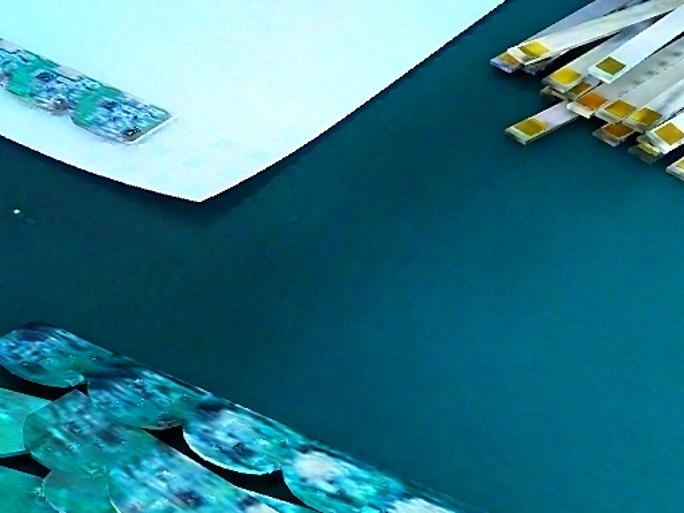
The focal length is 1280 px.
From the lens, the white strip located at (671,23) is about 46 centimeters away.
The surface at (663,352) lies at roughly 33 centimeters from the camera.
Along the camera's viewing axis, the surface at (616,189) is 39 centimeters out.
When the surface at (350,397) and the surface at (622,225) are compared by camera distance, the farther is the surface at (622,225).
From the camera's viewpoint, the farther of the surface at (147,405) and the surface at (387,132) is the surface at (387,132).
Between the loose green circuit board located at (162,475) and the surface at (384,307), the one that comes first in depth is the loose green circuit board located at (162,475).
